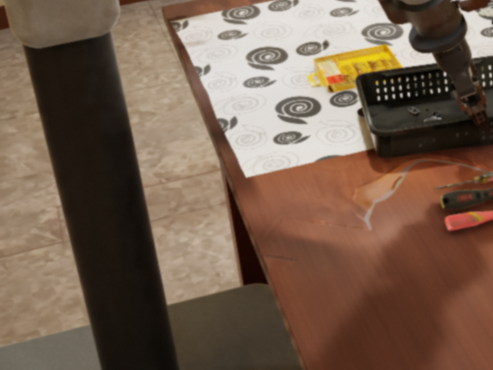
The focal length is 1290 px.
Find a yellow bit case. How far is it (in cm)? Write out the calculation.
Pixel: (371, 59)
Edges: (307, 78), (397, 60)
Size in the image = sqrt((397 - 307)**2 + (78 - 60)**2) = 92 px
Actual size ~ 15.1 cm
Depth = focal length * actual size / size in the image = 1290 * 15.1 / 92 = 211.7 cm
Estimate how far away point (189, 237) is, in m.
3.198
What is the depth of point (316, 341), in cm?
151.8
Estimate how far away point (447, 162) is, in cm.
184.5
